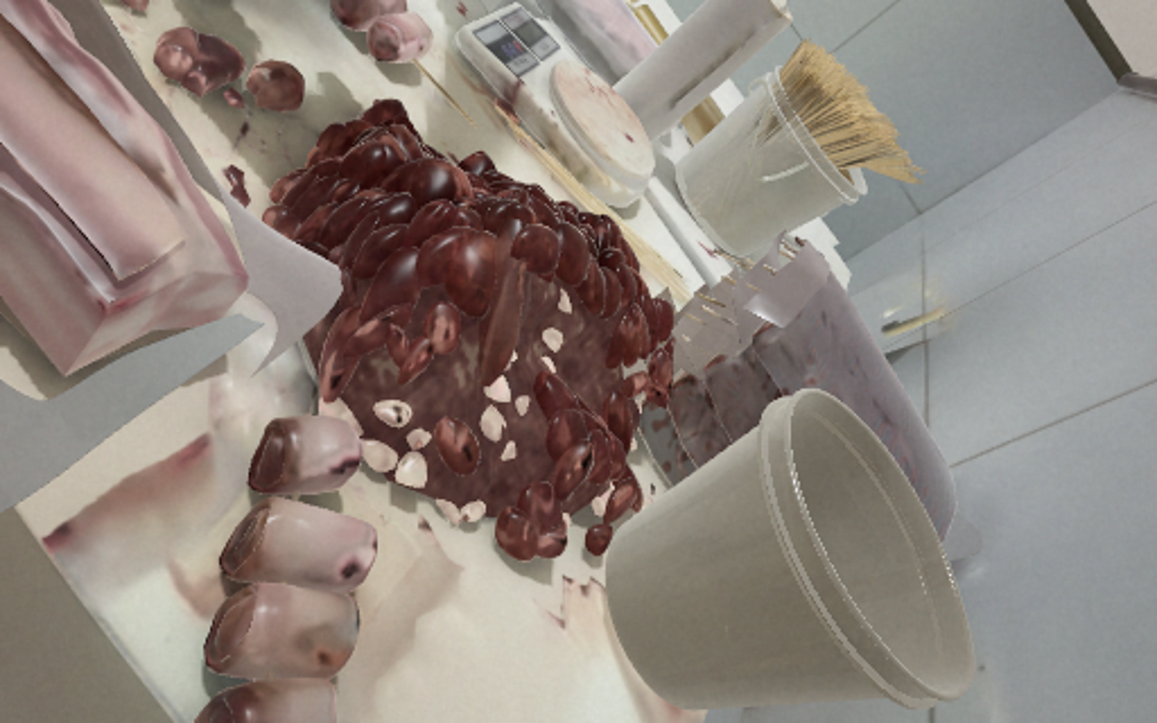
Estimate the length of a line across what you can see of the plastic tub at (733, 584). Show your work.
Actual size ~ 22.0 cm
Opposite edges: (632, 666), (928, 518)
Size in the image = sqrt((928 - 632)**2 + (666 - 518)**2) = 331 px
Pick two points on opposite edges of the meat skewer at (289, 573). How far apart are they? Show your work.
Actual size ~ 5.7 cm
Opposite edges: (219, 561), (359, 586)
Size in the image = sqrt((359 - 219)**2 + (586 - 561)**2) = 142 px
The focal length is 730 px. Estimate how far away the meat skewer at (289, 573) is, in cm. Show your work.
Depth = focal length * actual size / size in the image = 730 * 5.7 / 142 = 29.3 cm
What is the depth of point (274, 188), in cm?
42.2
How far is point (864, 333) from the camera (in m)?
0.580
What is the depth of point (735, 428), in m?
0.538
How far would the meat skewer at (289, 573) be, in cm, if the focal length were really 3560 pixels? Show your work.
Depth = focal length * actual size / size in the image = 3560 * 5.7 / 142 = 142.9 cm
